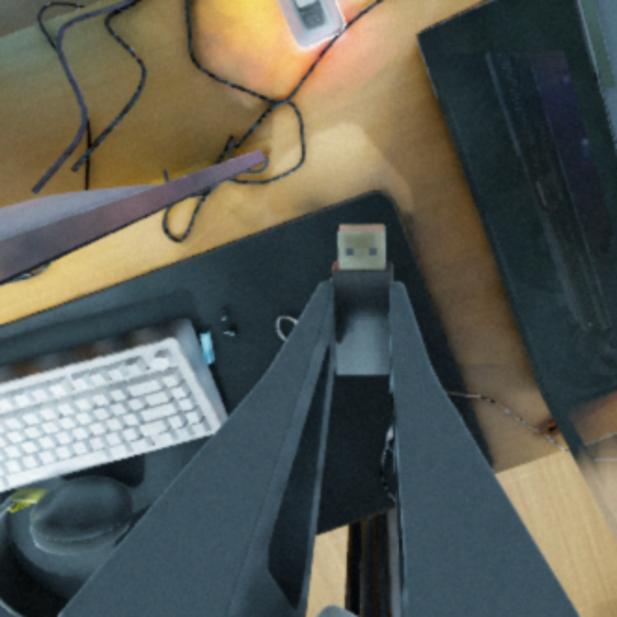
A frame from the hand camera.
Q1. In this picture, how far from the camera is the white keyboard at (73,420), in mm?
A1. 611 mm

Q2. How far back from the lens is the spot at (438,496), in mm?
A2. 75 mm

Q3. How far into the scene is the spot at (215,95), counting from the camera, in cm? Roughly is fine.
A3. 45 cm

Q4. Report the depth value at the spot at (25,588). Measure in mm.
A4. 764 mm

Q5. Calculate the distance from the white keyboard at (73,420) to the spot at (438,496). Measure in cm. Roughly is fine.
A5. 60 cm

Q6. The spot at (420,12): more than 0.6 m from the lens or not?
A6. no

